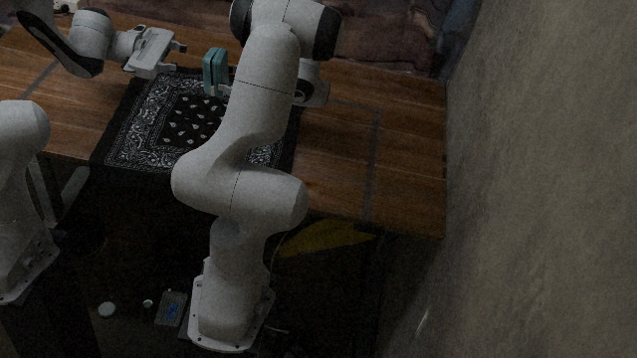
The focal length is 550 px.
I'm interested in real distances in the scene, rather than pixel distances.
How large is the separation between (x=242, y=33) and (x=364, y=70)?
3.338 feet

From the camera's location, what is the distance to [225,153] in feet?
3.094

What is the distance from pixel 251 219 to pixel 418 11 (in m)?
1.183

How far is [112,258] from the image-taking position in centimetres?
227.3

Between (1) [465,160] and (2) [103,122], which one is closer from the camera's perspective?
(1) [465,160]

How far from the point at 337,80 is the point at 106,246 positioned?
1227 millimetres

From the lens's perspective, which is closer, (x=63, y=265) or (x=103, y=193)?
(x=63, y=265)

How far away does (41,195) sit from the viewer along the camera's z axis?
86.21 inches

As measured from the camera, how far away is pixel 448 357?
1173 mm

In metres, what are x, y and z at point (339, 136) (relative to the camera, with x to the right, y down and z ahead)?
(0.066, -0.130, 1.676)

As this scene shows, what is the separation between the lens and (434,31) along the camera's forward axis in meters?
1.831

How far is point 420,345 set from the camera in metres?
1.441

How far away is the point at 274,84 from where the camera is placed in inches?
36.33

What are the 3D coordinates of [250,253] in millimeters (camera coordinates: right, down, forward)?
(-133, 144, 1061)

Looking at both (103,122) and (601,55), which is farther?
(103,122)

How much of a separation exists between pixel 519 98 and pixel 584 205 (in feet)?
1.443

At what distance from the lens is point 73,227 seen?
224.3 cm
